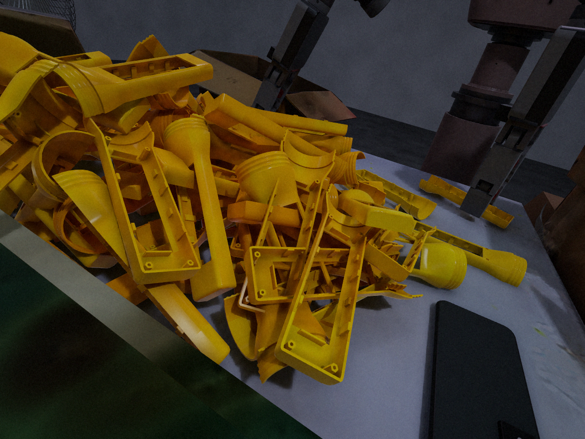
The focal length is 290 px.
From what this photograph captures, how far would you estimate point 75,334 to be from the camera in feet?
0.53

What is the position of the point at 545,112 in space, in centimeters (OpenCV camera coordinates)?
(33.1, -14.0, 37.6)

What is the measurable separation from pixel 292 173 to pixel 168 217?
0.355ft

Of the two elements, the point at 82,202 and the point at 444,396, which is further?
the point at 444,396

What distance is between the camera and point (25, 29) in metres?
0.60

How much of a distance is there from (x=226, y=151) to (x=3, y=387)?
0.24m

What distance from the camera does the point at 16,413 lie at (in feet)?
0.42

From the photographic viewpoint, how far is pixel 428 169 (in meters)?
0.92

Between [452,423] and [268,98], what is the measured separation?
60.0cm

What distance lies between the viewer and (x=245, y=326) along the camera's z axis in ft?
0.71

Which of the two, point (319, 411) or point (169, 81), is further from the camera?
point (169, 81)

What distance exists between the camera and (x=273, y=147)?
31.1cm

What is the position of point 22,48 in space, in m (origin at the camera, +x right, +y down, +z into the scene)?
(-0.255, -0.161, 0.272)

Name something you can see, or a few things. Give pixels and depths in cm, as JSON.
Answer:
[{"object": "heaped yellow casing", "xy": [104, 91], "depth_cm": 22.2}]

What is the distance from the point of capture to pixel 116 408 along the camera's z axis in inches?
5.36

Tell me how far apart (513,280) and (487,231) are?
0.14 meters

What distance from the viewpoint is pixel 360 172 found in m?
0.58

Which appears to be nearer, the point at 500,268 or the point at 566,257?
the point at 500,268
